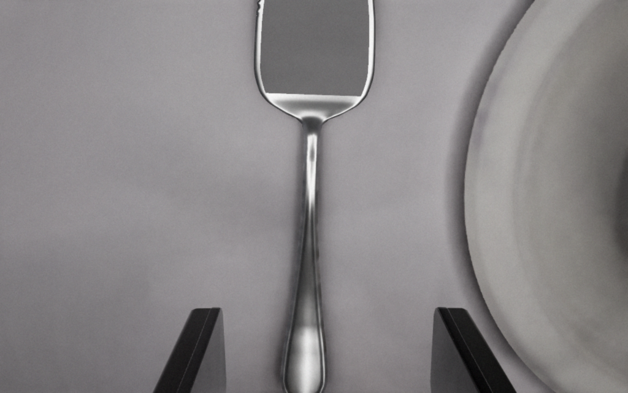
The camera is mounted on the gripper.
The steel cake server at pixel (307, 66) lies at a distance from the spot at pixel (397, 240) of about 3 in.
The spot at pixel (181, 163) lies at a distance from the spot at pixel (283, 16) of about 3 in.
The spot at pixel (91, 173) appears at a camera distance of 8 in.
